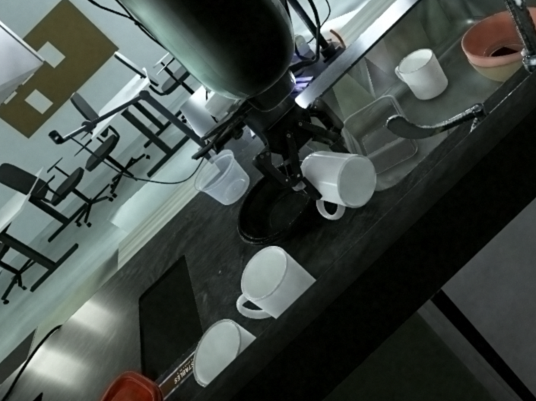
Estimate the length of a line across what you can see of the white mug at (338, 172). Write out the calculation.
True span ≈ 8.3 cm
Opposite edges: (330, 151), (354, 208)
Apparent span = √((354 − 330)² + (208 − 151)²) = 62 px
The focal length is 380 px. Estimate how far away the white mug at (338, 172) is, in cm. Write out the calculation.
Distance from the camera = focal length × true span ÷ apparent span = 380 × 8.3 ÷ 62 = 50.9 cm
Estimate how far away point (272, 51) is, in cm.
29.1
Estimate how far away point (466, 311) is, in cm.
109.5
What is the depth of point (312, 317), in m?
0.387
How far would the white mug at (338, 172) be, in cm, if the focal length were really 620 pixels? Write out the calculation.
Distance from the camera = focal length × true span ÷ apparent span = 620 × 8.3 ÷ 62 = 83.0 cm
